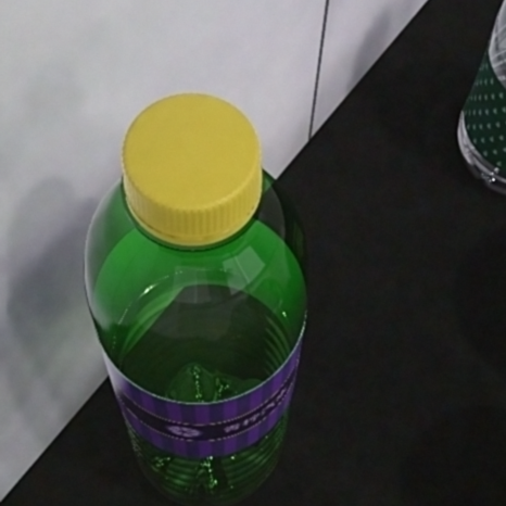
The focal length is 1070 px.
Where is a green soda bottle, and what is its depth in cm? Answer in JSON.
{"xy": [185, 368], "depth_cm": 27.0}
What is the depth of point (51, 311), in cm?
36.1
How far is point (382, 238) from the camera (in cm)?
49.8
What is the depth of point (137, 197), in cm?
22.9
